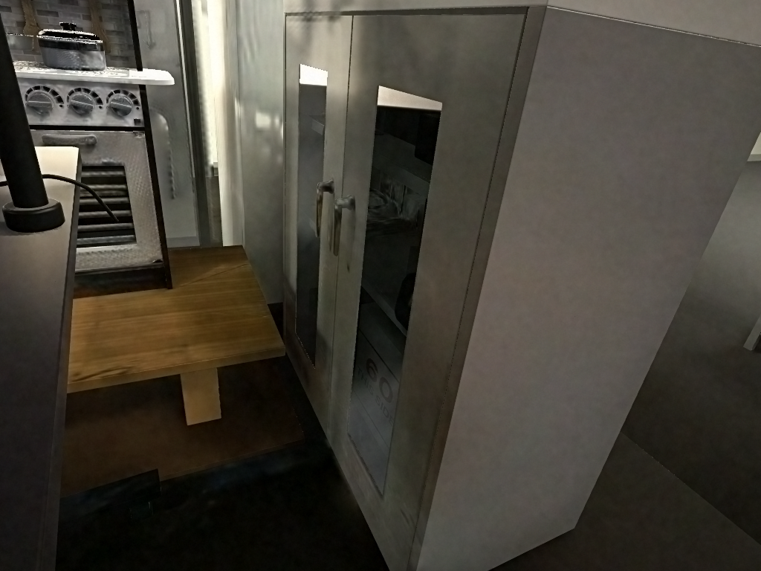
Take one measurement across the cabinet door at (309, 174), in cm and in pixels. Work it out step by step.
True size ≈ 98.5 cm
Opposite edges: (297, 375), (319, 15)
Apparent size = √((319 − 297)² + (375 − 15)²) = 361 px
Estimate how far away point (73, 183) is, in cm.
56.3
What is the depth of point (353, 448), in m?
1.05
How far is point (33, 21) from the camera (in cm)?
106.0
